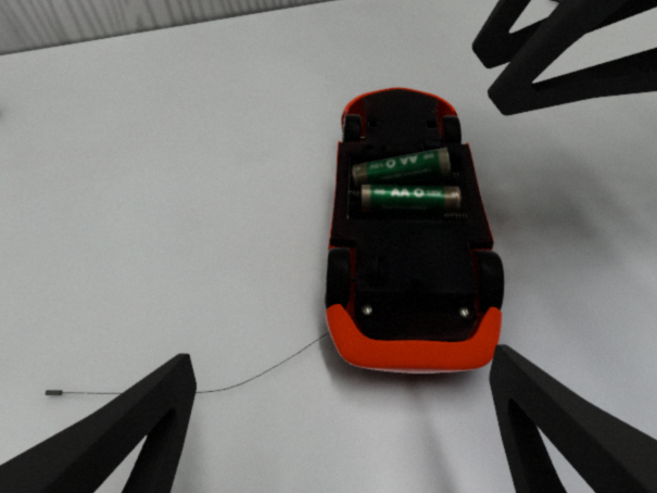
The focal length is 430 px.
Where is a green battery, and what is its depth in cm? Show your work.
Position in the image: (379, 200)
Edge pixels: (360, 197), (461, 199)
Apparent size = sqrt((461 - 360)^2 + (199 - 197)^2) = 101 px
Actual size: about 4.9 cm
Depth = focal length * actual size / apparent size = 430 * 4.9 / 101 = 20.9 cm
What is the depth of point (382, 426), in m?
0.173
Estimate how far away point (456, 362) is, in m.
0.162
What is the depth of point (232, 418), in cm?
17.5
